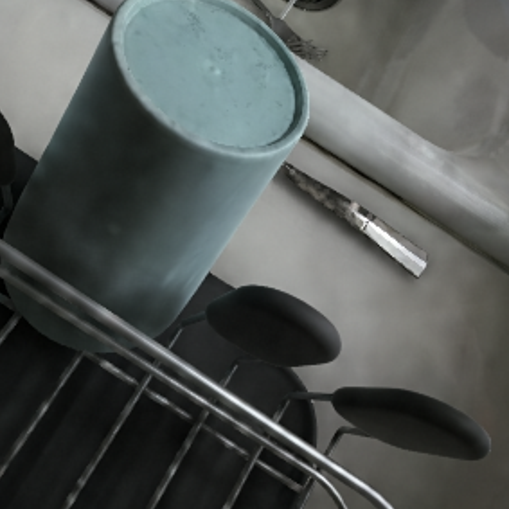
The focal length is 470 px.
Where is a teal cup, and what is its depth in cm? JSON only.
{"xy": [184, 130], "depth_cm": 10.2}
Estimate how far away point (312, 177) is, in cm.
30.2
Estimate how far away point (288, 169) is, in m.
0.286
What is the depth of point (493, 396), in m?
0.308
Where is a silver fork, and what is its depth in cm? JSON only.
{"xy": [376, 229], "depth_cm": 29.5}
